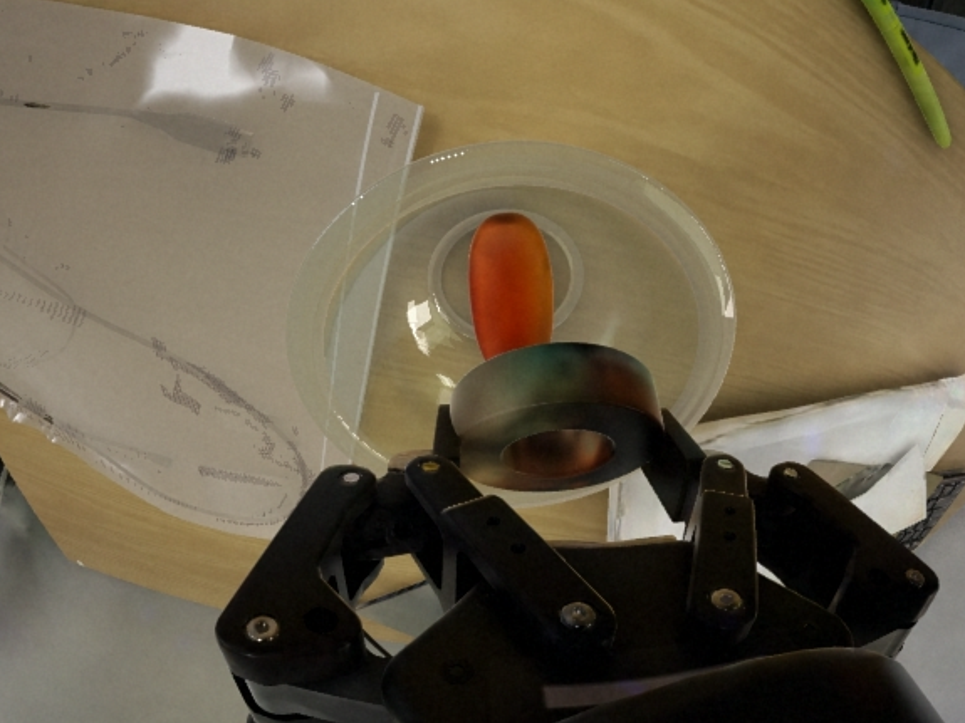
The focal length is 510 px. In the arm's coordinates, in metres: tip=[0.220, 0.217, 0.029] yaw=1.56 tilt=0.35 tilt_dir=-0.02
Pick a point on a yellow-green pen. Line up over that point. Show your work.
Yellow-green pen: pixel (915, 81)
Spot straight below the gripper: (532, 303)
Offset right in the image ≈ 0.188 m
Offset up in the image ≈ 0.141 m
Image right, in the arm's axes = (cos(yaw), sin(yaw)) = (cos(1.56), sin(1.56)) = (0.011, 1.000)
Image up, in the arm's axes = (-sin(yaw), cos(yaw)) = (-1.000, 0.011)
Move = offset right × image right + offset up × image up = 0.188 × (0.011, 1.000) + 0.141 × (-1.000, 0.011) = (-0.139, 0.190) m
Goal = tip + move = (0.220, 0.217) + (-0.139, 0.190) = (0.081, 0.407) m
Length of the move = √((-0.139)² + 0.190²) = 0.235 m
Lined up already (within 0.02 m)? 0.235 ≥ 0.02, so no
